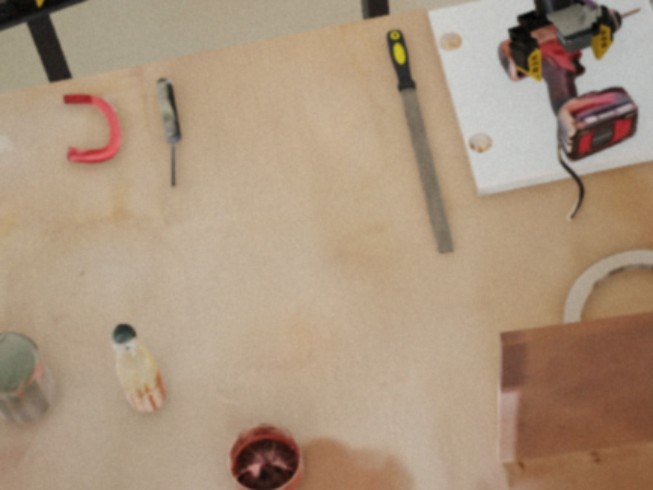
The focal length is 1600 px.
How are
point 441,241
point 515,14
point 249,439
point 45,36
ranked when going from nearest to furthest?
point 249,439 < point 441,241 < point 515,14 < point 45,36

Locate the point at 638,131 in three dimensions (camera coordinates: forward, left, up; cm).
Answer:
(248.7, -48.2, 17.5)

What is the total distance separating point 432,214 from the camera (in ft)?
8.06

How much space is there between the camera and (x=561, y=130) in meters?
2.43

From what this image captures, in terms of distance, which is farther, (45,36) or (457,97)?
(45,36)

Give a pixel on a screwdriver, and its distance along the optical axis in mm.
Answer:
[174, 124], 2559 mm

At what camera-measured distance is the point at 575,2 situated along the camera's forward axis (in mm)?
2401

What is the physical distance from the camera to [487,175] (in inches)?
97.21

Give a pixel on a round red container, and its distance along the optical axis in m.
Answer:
[255,474], 2.256 m

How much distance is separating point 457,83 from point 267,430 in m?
0.66

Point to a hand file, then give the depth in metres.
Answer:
(426, 171), 2.495 metres

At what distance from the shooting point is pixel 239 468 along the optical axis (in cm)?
226.3

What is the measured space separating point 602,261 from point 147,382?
27.35 inches

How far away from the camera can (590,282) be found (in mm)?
2363

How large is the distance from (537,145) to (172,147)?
1.890 feet

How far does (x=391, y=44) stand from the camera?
2608mm

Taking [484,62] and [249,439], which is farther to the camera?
[484,62]

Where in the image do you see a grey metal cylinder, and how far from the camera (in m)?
(21,401), 2.275 m

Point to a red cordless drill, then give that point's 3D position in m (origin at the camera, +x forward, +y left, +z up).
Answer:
[619, 113], at (2.406, -0.437, 0.196)

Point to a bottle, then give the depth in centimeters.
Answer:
(137,362), 220.7 centimeters

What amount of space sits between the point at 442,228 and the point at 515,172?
0.14 m

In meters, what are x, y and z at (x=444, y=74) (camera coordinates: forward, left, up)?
(2.591, -0.190, 0.275)

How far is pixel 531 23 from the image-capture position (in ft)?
7.80
